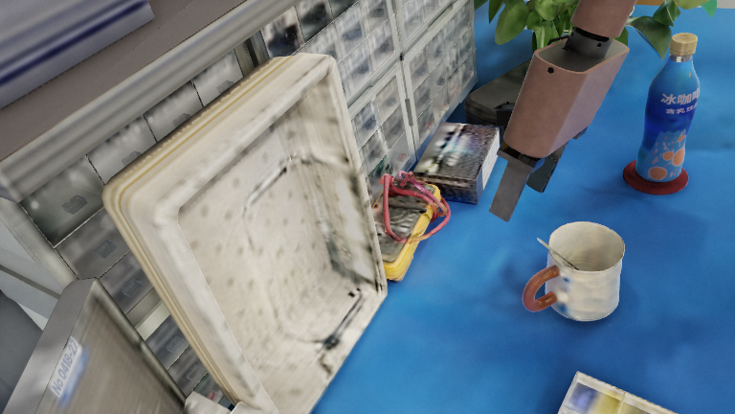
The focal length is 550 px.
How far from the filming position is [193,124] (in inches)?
19.15

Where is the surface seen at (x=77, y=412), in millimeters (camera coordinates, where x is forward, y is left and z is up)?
(403, 211, -149)

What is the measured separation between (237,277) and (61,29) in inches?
12.99

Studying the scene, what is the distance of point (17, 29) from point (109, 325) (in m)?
0.25

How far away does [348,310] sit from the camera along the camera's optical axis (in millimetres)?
725

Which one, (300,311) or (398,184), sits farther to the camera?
(398,184)

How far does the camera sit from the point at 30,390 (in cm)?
37.8

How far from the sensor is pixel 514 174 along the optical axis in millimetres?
531

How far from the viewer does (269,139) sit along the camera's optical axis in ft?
1.95

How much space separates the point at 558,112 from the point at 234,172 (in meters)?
0.31

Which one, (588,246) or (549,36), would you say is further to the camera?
(549,36)

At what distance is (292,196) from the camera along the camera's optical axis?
652mm

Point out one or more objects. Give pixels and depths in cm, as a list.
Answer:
- white tray (232,192): 56.1 cm
- white mug (577,295): 63.0 cm
- blue drink bottle (673,128): 74.3 cm
- small box (452,163): 85.5 cm

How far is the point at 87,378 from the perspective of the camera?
16.57 inches

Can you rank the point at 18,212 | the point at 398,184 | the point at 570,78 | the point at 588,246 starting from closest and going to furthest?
1. the point at 18,212
2. the point at 570,78
3. the point at 588,246
4. the point at 398,184

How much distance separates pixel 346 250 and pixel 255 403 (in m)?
0.24

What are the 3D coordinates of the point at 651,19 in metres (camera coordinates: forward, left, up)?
(0.909, -0.465, 0.306)

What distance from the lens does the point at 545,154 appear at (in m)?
0.49
